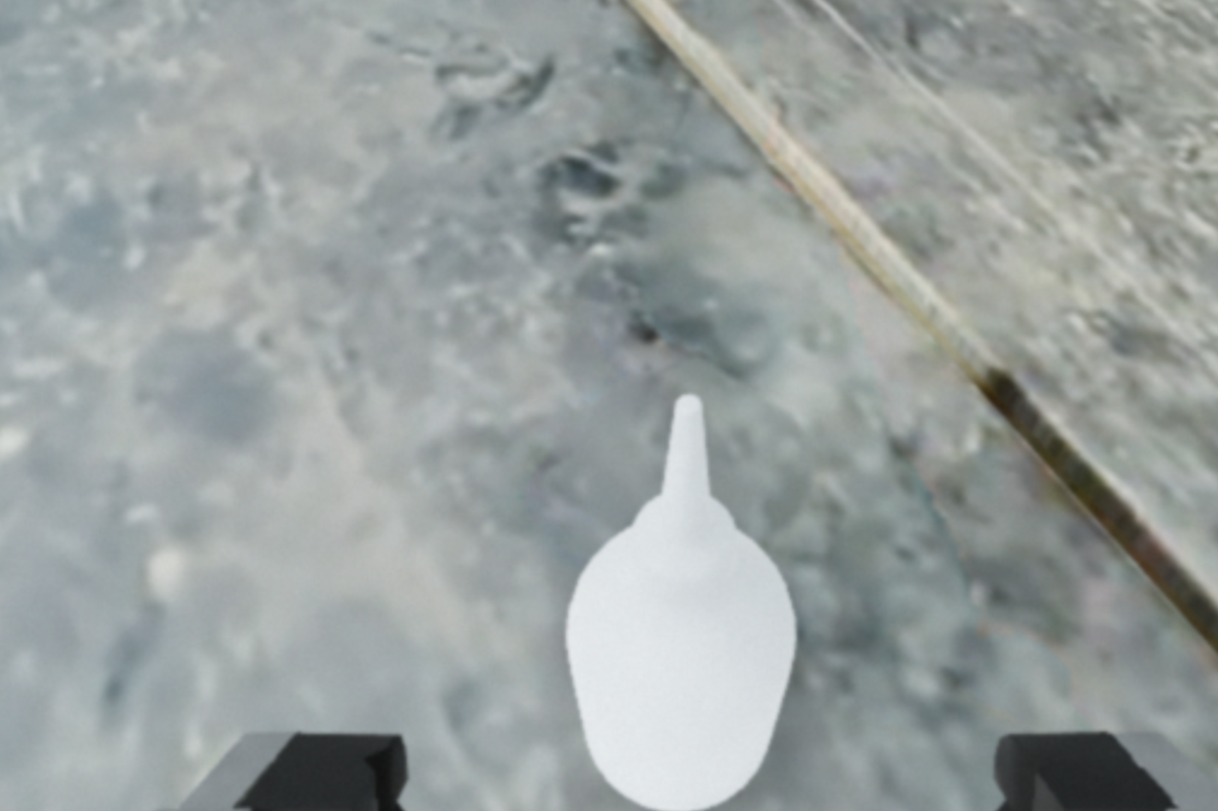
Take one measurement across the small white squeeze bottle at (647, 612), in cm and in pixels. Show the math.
Real span ~ 2.9 cm
Edge pixels: (566, 630), (784, 582)
Span in the image = sqrt((784 - 566)**2 + (630 - 582)**2) = 223 px
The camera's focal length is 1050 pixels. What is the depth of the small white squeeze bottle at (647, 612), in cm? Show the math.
Depth = focal length * real span / span in the image = 1050 * 2.9 / 223 = 13.7 cm
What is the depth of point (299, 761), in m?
0.09
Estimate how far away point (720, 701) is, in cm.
12.8
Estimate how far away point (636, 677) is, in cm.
12.7
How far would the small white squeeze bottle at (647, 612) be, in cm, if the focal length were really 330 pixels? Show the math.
Depth = focal length * real span / span in the image = 330 * 2.9 / 223 = 4.3 cm
